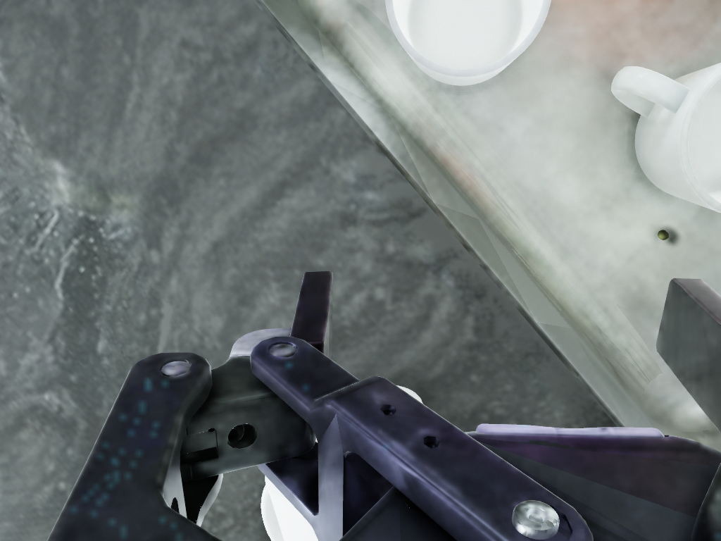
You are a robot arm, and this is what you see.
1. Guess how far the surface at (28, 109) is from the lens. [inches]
11.0 inches
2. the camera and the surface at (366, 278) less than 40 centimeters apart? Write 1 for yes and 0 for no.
1
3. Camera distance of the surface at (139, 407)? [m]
0.098 meters
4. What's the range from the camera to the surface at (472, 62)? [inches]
14.9 inches
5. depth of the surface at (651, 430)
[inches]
3.9 inches
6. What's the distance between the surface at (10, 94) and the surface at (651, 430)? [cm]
29.0 centimeters
